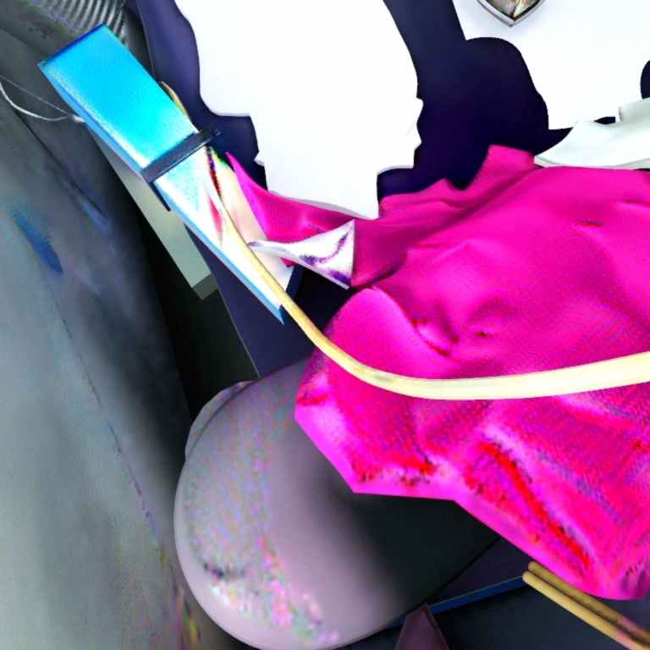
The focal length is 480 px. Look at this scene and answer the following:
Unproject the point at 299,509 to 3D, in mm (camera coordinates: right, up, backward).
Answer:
(-20, -142, -370)

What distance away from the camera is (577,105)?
2.051 ft

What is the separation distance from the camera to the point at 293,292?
1.713ft

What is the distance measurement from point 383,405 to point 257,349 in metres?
0.25

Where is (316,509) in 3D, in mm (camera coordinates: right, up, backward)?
(-6, -142, -371)

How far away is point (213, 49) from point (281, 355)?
0.44 metres

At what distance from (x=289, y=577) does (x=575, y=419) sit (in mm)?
229

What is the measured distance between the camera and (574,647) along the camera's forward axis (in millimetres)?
465

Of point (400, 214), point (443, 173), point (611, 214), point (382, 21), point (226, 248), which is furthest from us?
point (382, 21)

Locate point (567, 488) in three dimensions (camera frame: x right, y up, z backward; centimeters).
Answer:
(14.6, -9.9, -29.1)

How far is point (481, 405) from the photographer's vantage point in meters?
0.31

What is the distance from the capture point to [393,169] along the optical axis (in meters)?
0.61

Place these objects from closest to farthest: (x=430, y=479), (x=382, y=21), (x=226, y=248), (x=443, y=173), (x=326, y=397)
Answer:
1. (x=430, y=479)
2. (x=326, y=397)
3. (x=226, y=248)
4. (x=443, y=173)
5. (x=382, y=21)

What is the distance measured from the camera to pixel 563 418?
0.30 meters

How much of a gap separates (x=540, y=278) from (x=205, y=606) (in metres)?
0.35

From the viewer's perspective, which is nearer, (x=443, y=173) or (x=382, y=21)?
(x=443, y=173)

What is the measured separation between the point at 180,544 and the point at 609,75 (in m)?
0.74

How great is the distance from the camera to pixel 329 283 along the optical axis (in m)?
0.57

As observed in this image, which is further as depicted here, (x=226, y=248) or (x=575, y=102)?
(x=575, y=102)

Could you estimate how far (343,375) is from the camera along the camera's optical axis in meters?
0.35

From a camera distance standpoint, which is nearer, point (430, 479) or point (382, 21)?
point (430, 479)

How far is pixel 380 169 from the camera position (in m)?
0.60

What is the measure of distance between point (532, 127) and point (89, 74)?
54.4 cm
